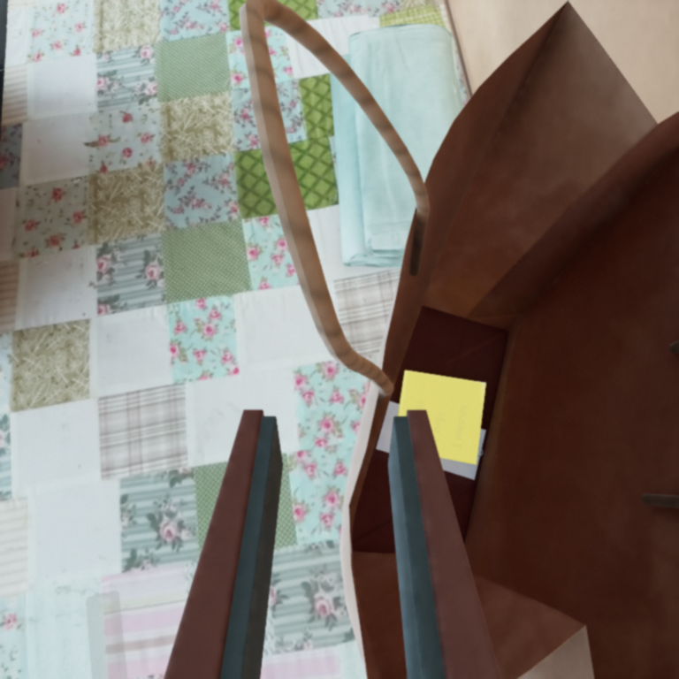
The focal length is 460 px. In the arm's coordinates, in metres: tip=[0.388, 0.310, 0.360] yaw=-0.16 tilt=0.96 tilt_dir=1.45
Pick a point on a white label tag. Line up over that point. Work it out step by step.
White label tag: pixel (449, 467)
Where the gripper would land: (354, 451)
Gap right in the picture ≈ 0.087 m
Gap up in the picture ≈ -0.013 m
Picture right, in the arm's axes = (cos(yaw), sin(yaw)) = (cos(-0.16), sin(-0.16)) = (0.987, -0.159)
Picture up, in the arm's axes = (-sin(yaw), cos(yaw)) = (0.159, 0.987)
Move = gap right × picture right + gap up × picture up = 0.087 × (0.987, -0.159) + (-0.013) × (0.159, 0.987) = (0.084, -0.027) m
Target = tip + move = (0.388, 0.310) + (0.084, -0.027) = (0.472, 0.283) m
Distance to move = √(0.084² + (-0.027)²) = 0.088 m
Lined up to begin with (within 0.02 m)? 0.088 ≥ 0.02, so no
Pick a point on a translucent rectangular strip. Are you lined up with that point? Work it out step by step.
Translucent rectangular strip: pixel (110, 656)
Where the gripper would land: (354, 451)
Gap right in the picture ≈ -0.212 m
Gap up in the picture ≈ -0.173 m
Picture right, in the arm's axes = (cos(yaw), sin(yaw)) = (cos(-0.16), sin(-0.16)) = (0.987, -0.159)
Picture up, in the arm's axes = (-sin(yaw), cos(yaw)) = (0.159, 0.987)
Move = gap right × picture right + gap up × picture up = -0.212 × (0.987, -0.159) + (-0.173) × (0.159, 0.987) = (-0.237, -0.137) m
Target = tip + move = (0.388, 0.310) + (-0.237, -0.137) = (0.151, 0.173) m
Distance to move = √((-0.237)² + (-0.137)²) = 0.274 m
Lined up (within 0.02 m)? 0.274 ≥ 0.02, so no
